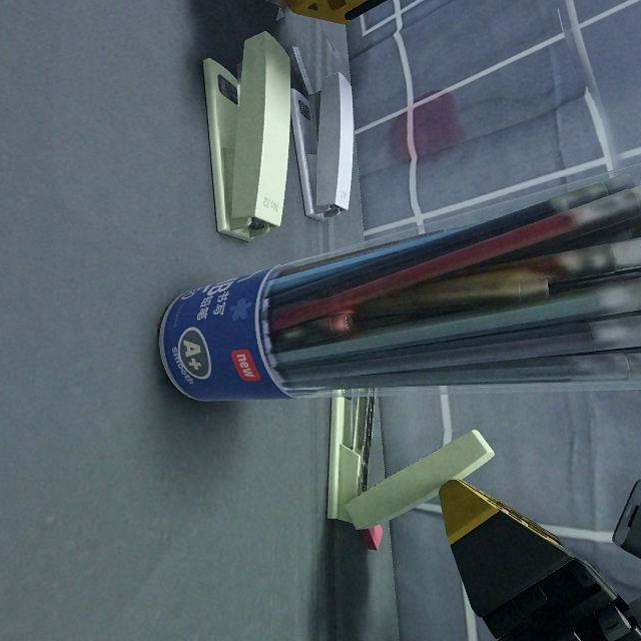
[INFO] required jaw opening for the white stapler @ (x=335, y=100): 5.1 centimetres
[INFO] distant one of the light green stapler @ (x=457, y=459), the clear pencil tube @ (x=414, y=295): The light green stapler
